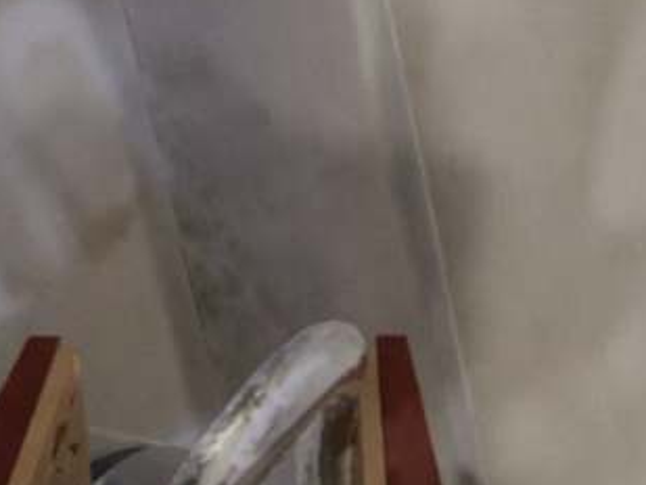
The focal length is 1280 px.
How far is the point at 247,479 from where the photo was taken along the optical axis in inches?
4.20

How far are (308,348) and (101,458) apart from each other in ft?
0.313

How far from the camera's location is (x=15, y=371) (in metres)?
0.134

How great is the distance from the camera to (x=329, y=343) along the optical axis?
11.6cm

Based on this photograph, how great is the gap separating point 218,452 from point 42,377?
0.035 m

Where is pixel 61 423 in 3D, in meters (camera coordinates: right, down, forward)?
(-0.027, 0.018, 0.131)

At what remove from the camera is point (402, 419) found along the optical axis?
0.126 m

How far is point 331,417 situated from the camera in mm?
130

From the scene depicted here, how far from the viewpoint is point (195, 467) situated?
0.345ft

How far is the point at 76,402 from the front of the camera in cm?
13.9

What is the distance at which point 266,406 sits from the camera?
10.8cm

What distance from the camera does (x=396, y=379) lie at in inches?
5.23

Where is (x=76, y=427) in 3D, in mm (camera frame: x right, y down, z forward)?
(-27, 20, 138)

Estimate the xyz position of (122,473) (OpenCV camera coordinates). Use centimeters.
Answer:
(-2.9, 3.4, 18.8)
